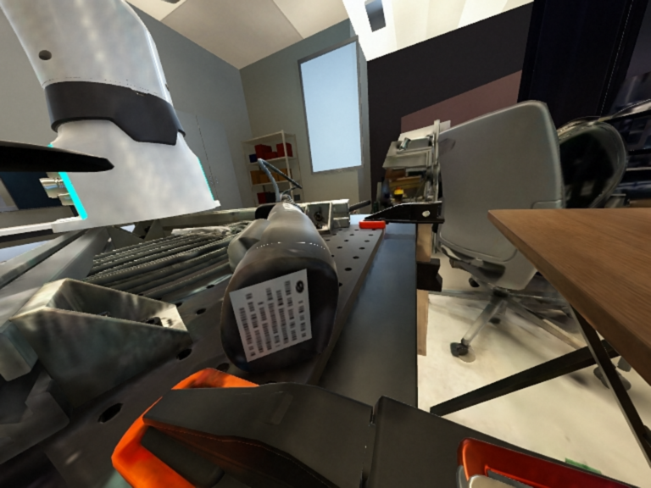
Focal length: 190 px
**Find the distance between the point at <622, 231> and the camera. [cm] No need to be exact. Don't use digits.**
Twenty-two centimetres.

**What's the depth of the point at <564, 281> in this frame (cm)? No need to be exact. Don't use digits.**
Fifteen centimetres.

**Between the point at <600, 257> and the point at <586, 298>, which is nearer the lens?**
The point at <586, 298>.

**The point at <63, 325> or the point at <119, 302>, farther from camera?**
The point at <119, 302>.

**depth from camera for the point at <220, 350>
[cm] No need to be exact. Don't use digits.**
Nine centimetres.

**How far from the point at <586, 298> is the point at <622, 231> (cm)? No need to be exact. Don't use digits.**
Twenty centimetres.

